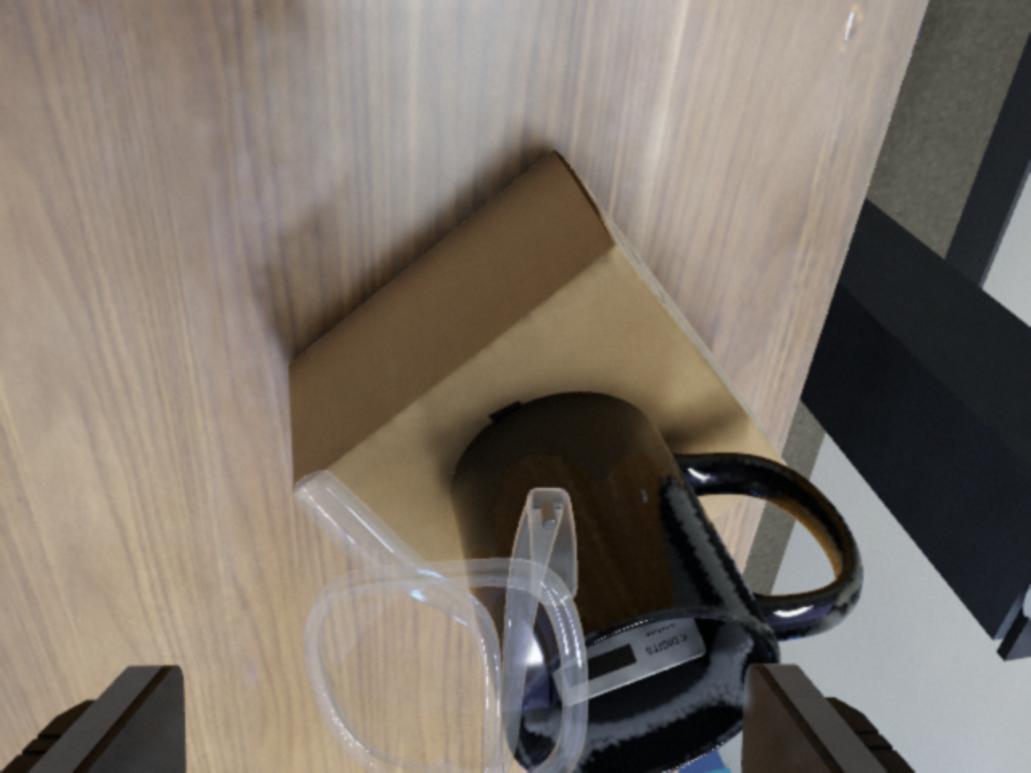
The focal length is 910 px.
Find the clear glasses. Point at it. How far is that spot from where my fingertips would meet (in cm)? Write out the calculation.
Where the fingertips would meet: at (467, 706), depth: about 14.4 cm
Clear glasses: at (490, 702), depth: about 15.1 cm
Forward = object depth - fingertip depth = 15.1 - 14.4 = 0.7 cm
Right of the fingertips: about 0.3 cm
Down from the fingertips: about 0.2 cm
Straight-line distance = sqrt(forward^2 + right^2 + down^2) = sqrt(0.7^2 + 0.3^2 + 0.2^2) = 0.8 cm
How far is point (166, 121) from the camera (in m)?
0.341
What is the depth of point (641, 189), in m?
0.402
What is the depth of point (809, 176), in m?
0.417
